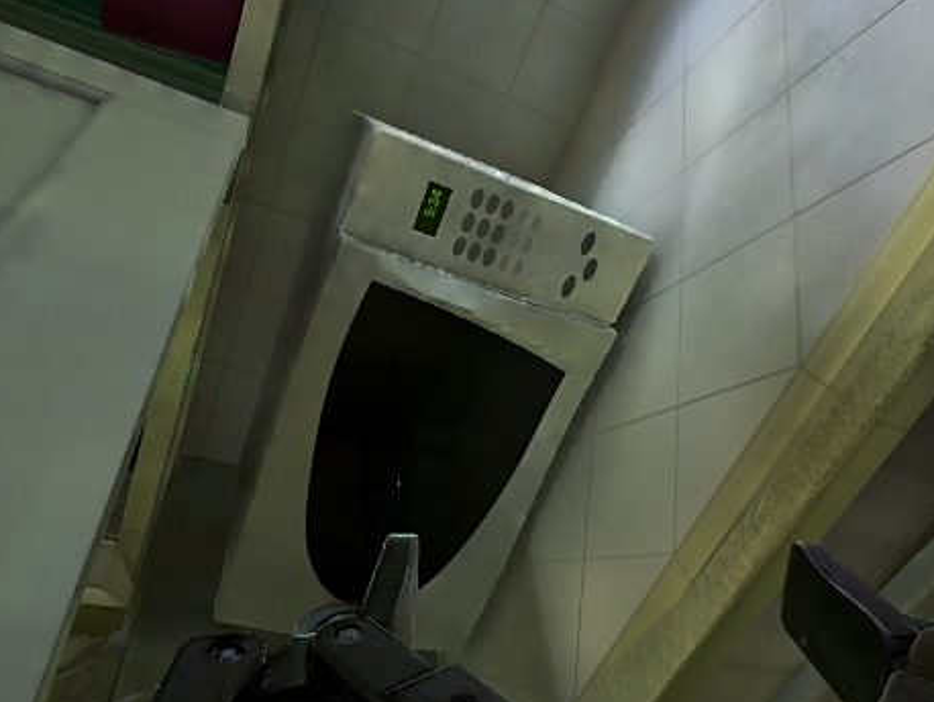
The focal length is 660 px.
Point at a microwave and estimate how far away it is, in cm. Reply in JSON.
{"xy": [400, 390], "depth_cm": 52.9}
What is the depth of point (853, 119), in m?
0.410
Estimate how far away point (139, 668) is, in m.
0.604
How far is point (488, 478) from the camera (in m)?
0.588
